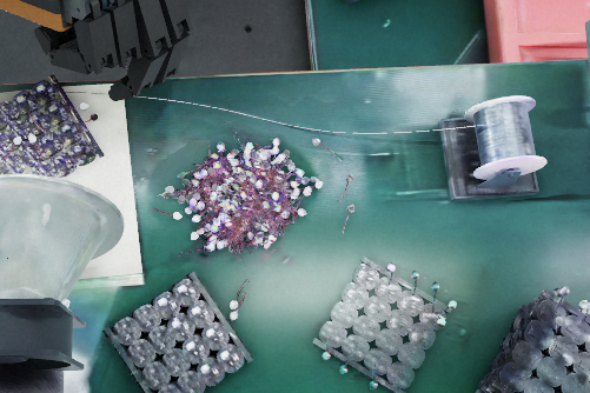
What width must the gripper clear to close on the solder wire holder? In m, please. 0.098 metres
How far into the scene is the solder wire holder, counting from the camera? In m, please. 0.937 metres
